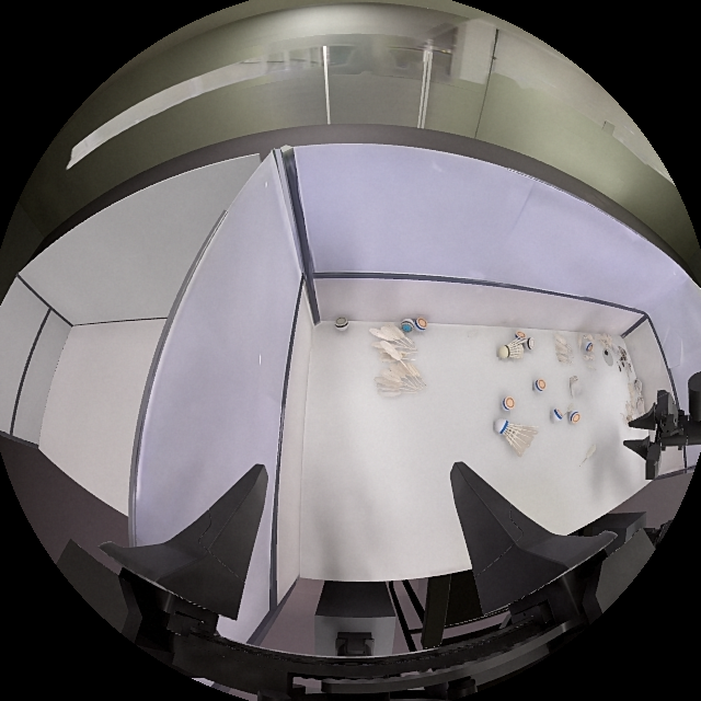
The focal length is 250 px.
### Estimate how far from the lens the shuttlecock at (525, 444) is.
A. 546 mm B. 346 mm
B

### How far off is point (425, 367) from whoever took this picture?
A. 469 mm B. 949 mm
A

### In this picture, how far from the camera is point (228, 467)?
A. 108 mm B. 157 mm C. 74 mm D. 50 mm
B

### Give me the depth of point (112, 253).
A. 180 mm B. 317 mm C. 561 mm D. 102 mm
B

